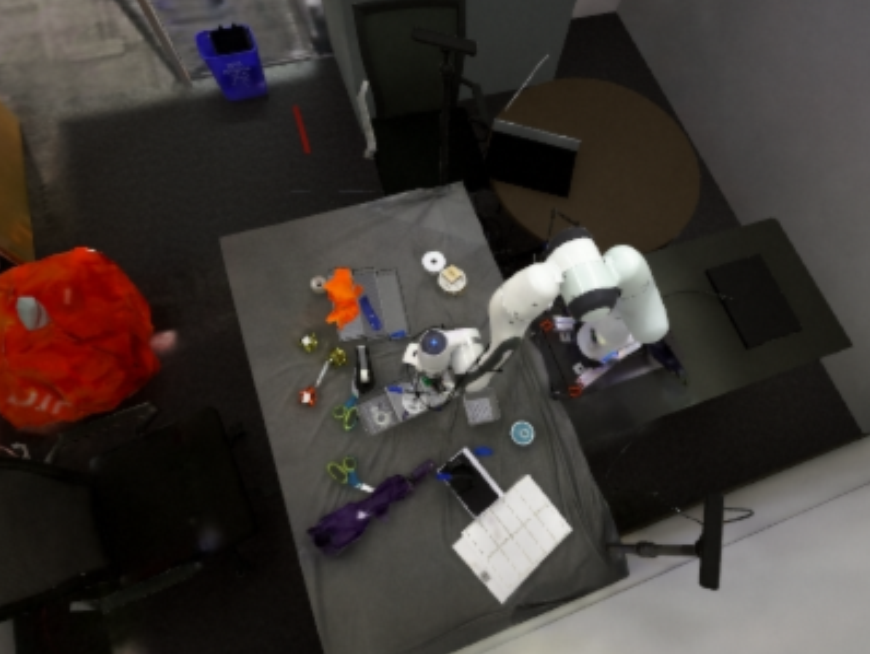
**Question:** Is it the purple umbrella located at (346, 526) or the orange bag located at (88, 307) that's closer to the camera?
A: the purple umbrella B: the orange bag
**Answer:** A

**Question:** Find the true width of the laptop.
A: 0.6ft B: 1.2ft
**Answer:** B

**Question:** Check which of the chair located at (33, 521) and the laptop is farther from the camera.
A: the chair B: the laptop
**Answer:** B

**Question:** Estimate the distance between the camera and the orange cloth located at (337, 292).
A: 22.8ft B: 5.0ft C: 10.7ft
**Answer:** B

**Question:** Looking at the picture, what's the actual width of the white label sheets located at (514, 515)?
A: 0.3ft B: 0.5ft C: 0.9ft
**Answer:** C

